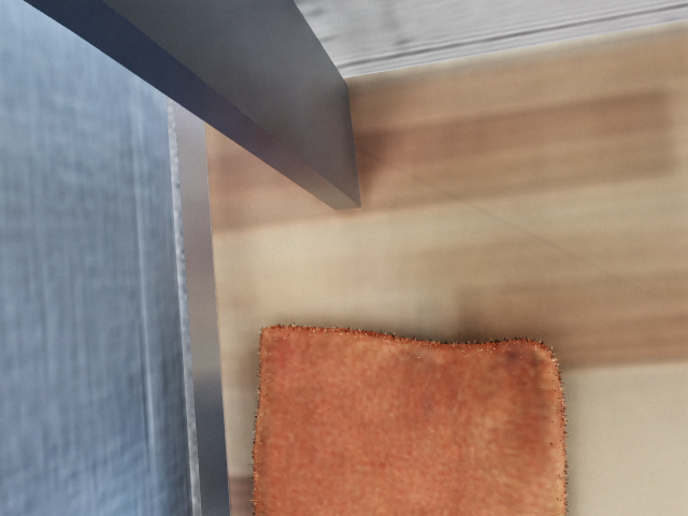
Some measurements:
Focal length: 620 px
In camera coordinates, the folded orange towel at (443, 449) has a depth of 200 mm.
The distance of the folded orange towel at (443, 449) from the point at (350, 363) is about 41 mm.
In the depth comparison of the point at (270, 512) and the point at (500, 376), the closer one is the point at (500, 376).
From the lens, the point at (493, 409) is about 186 mm away.
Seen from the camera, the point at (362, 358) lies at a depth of 210 mm.
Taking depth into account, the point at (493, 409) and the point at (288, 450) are 73 mm apart.
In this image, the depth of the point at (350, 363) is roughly 211 mm.
